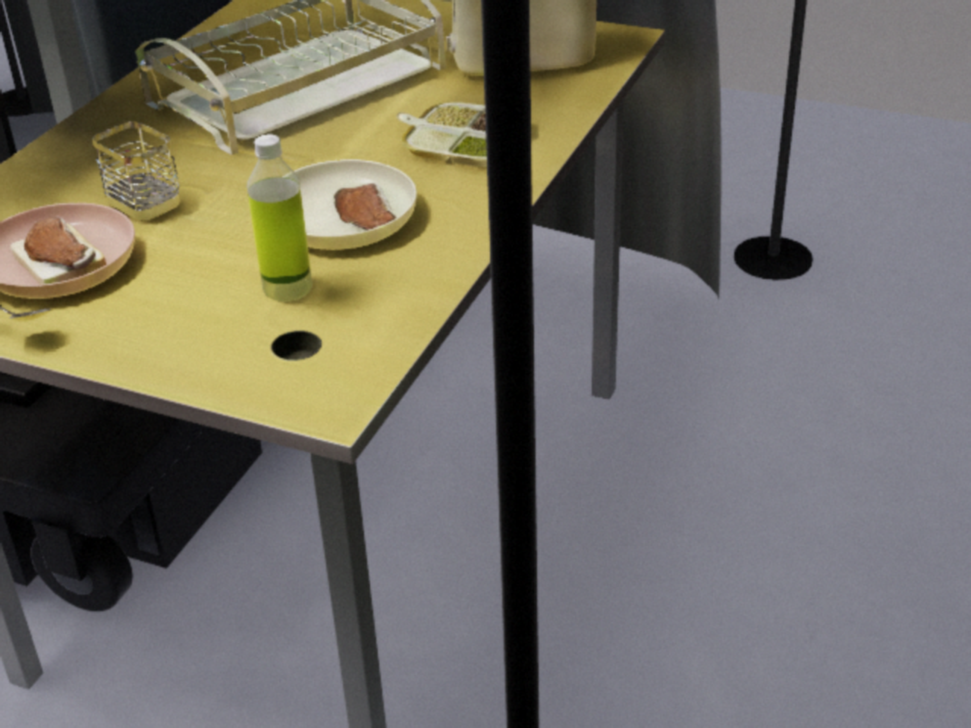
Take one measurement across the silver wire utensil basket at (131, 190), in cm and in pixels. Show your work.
True size ≈ 10.8 cm
Opposite edges: (101, 179), (174, 162)
Size in the image = √((174 − 101)² + (179 − 162)²) = 75 px
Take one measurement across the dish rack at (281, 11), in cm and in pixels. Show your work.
True size ≈ 48.0 cm
Opposite edges: (153, 107), (442, 28)
Size in the image = √((442 − 153)² + (107 − 28)²) = 300 px
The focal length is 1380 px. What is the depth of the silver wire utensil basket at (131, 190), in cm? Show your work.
Depth = focal length × true size / size in the image = 1380 × 10.8 / 75 = 198.7 cm
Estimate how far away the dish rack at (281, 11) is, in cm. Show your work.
Depth = focal length × true size / size in the image = 1380 × 48.0 / 300 = 220.8 cm
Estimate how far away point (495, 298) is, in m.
0.77
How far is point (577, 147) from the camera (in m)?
2.05
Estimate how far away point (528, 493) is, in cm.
85.2
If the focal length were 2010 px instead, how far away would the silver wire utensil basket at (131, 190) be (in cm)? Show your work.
Depth = focal length × true size / size in the image = 2010 × 10.8 / 75 = 289.4 cm
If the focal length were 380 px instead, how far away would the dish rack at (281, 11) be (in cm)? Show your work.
Depth = focal length × true size / size in the image = 380 × 48.0 / 300 = 60.8 cm
